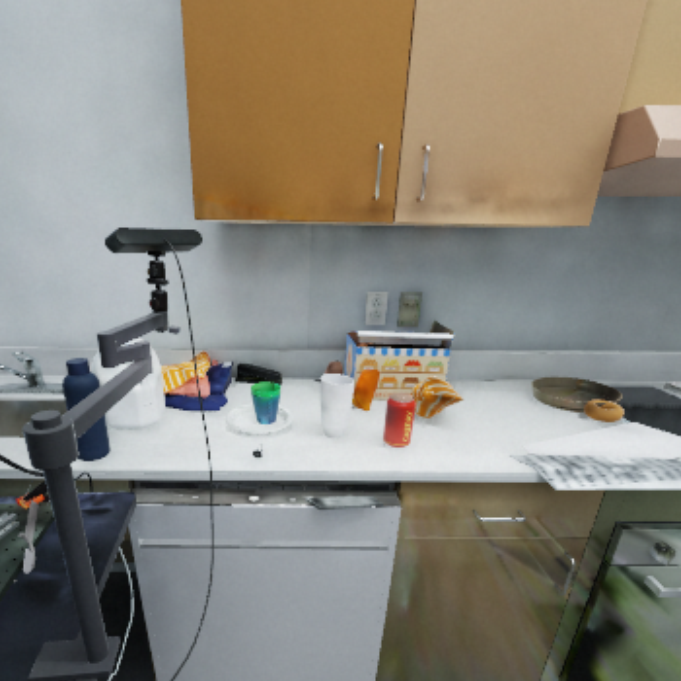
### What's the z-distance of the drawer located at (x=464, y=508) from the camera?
976 mm

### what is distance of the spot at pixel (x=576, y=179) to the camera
1131 mm

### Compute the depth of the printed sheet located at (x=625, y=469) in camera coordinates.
994 mm

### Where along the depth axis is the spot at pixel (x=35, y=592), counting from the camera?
535 mm

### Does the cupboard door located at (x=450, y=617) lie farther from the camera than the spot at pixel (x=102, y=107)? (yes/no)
No

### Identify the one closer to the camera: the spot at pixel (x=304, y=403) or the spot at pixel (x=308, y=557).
The spot at pixel (x=308, y=557)

